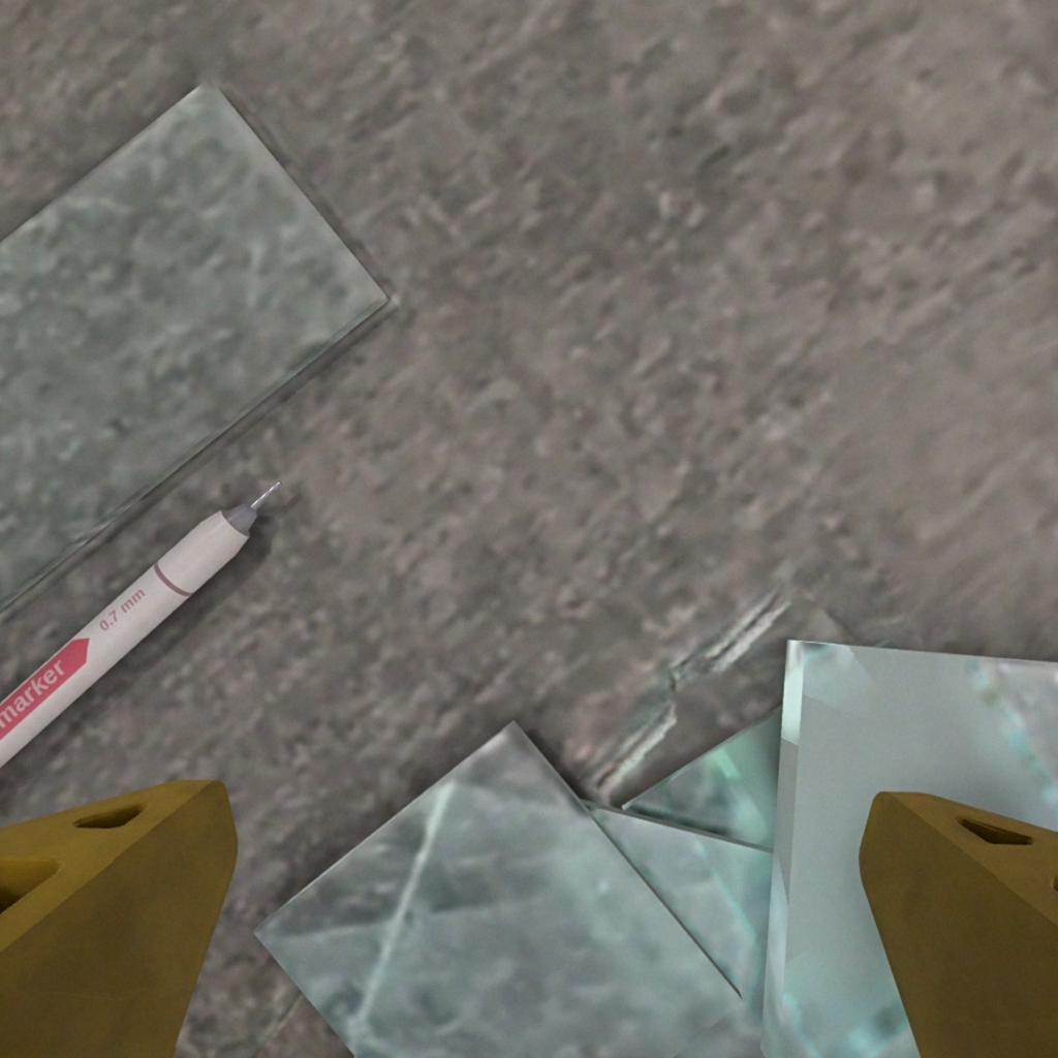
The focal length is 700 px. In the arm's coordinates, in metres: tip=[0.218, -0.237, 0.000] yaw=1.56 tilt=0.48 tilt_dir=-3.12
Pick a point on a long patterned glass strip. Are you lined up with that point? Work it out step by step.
Long patterned glass strip: at (124, 384)
Spot straight below the gripper: (547, 717)
Error right in the picture ≈ -0.095 m
Error up in the picture ≈ 0.072 m
Picture right, in the arm's axes = (cos(yaw), sin(yaw)) = (cos(1.56), sin(1.56)) = (0.011, 1.000)
Picture up, in the arm's axes = (-sin(yaw), cos(yaw)) = (-1.000, 0.011)
Move = error right × picture right + error up × picture up = -0.095 × (0.011, 1.000) + 0.072 × (-1.000, 0.011) = (-0.073, -0.094) m
Goal = tip + move = (0.218, -0.237) + (-0.073, -0.094) = (0.145, -0.331) m
Distance to move = √((-0.073)² + (-0.094)²) = 0.119 m
Lined up (within 0.02 m)? 0.119 ≥ 0.02, so no
